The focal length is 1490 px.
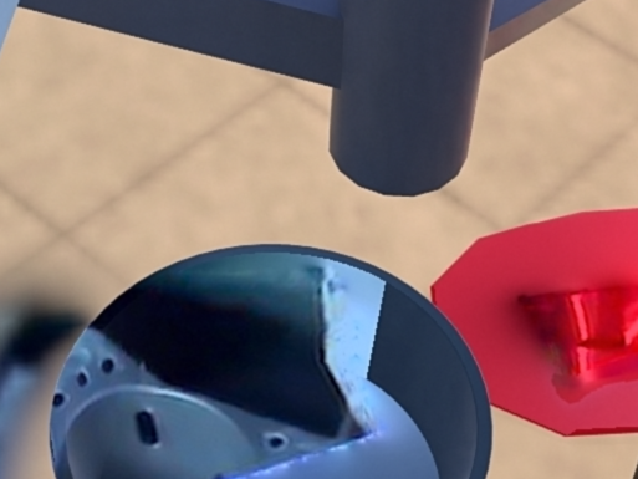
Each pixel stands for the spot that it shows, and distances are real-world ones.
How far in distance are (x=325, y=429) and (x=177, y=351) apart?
12.8 centimetres

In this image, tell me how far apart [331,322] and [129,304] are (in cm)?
16.3

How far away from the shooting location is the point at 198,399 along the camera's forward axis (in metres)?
1.153

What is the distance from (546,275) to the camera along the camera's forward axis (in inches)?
53.32

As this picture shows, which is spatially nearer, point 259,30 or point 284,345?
point 259,30

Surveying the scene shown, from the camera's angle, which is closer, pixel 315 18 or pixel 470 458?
pixel 315 18

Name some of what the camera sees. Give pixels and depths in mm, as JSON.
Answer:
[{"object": "dark blue bucket", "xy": [270, 451], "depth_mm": 1127}]

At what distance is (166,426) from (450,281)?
0.343 metres

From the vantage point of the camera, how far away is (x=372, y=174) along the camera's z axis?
3.337 feet

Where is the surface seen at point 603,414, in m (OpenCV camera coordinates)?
(0.244, 0.150, 1.274)

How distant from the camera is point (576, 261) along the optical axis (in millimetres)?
1363

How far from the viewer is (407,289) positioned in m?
1.090

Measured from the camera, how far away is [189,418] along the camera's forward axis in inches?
44.97

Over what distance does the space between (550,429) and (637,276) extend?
0.173 metres

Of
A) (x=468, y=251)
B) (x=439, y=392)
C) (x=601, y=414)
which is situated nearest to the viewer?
(x=439, y=392)

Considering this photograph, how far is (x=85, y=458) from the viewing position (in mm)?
1063

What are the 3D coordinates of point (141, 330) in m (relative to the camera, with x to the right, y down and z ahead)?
(-0.130, 0.066, 1.101)

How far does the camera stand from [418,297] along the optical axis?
3.560ft
